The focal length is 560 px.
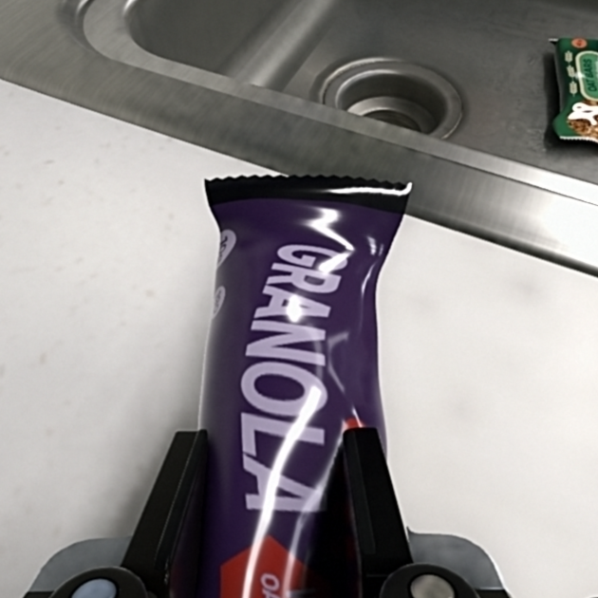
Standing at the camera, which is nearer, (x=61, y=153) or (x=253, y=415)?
(x=253, y=415)

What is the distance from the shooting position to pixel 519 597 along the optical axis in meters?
0.148

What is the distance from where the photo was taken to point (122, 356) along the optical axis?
18.2 cm

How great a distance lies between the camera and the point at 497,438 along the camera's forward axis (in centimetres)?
16.8

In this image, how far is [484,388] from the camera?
0.176 metres

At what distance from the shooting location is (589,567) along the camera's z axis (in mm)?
151

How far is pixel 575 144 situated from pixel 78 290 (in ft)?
1.237

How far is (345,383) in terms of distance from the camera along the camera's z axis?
0.380 ft

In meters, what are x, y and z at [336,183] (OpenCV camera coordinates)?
(0.009, -0.029, 0.137)

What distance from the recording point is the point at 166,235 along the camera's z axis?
207mm

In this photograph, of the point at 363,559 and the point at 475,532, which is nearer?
the point at 363,559

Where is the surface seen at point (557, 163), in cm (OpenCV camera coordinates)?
(18.9, -10.0, 40.4)

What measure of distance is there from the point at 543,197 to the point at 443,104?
0.273 m

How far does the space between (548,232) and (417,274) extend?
5.1 cm

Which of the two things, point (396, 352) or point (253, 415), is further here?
point (396, 352)

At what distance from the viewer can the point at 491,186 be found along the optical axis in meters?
0.213

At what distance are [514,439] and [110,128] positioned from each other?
0.197m
